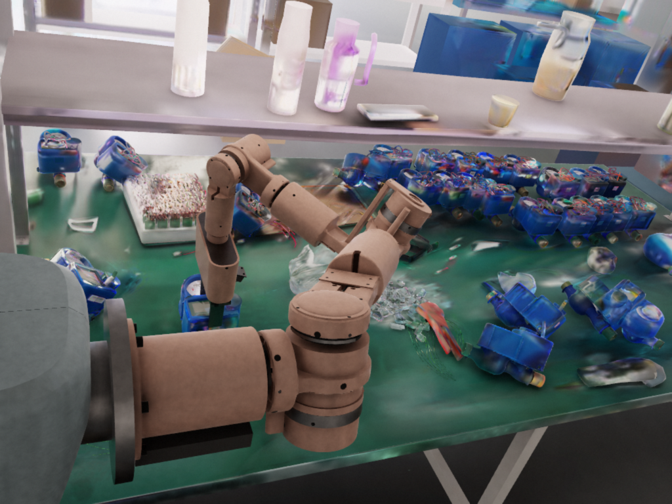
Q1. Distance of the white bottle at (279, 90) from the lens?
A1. 1.16m.

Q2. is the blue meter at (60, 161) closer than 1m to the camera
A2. No.

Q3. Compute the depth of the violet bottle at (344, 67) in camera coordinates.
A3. 1.19m.

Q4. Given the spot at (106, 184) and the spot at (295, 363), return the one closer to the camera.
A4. The spot at (295, 363).

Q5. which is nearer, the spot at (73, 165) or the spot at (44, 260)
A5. The spot at (44, 260).

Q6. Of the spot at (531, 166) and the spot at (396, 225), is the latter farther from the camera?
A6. No.

